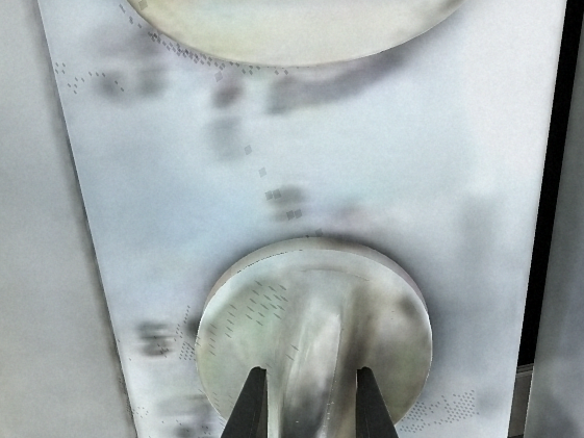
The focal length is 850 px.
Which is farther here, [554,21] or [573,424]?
[573,424]

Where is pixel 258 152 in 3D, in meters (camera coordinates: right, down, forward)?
(-0.006, -0.013, 0.161)

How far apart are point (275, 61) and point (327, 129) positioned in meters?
0.025

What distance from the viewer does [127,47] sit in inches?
5.91

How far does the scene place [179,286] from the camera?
0.179 meters

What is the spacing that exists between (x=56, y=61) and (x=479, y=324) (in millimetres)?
102

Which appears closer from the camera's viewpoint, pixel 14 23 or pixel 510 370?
pixel 14 23

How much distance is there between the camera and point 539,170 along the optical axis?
16.3 cm

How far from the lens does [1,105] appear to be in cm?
15.6

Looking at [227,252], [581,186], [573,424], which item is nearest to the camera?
[227,252]

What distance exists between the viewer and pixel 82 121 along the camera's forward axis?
0.158 metres

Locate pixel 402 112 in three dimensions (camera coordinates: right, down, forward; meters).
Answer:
(0.020, -0.020, 0.156)

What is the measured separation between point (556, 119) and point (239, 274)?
108 millimetres

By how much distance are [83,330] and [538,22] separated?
0.112 metres

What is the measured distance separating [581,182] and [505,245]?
4.2cm

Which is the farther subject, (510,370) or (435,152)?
(510,370)

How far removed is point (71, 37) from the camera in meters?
0.149

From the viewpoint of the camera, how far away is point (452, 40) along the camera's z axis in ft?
0.487

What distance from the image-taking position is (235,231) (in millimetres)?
171

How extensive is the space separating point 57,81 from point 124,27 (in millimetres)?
17

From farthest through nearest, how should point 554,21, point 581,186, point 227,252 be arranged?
1. point 581,186
2. point 227,252
3. point 554,21

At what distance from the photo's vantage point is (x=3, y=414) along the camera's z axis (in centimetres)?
19.9

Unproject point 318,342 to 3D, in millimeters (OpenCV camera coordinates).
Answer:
(5, 22, 152)
